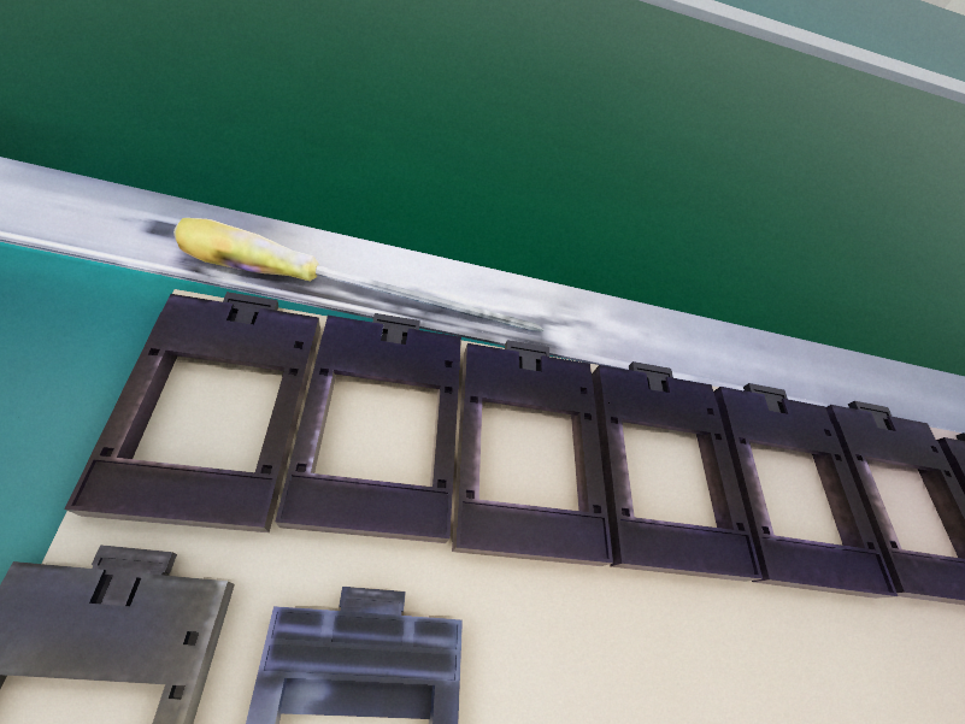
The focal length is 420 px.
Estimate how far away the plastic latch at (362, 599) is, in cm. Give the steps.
Actual size ≈ 1.8 cm
Endpoints: (339, 598), (404, 603)
Apparent size = sqrt((404 - 339)^2 + (603 - 598)^2) = 65 px
Depth = focal length * actual size / apparent size = 420 * 1.8 / 65 = 11.6 cm
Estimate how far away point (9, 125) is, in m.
0.201
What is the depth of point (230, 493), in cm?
12.6
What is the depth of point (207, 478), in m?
0.127
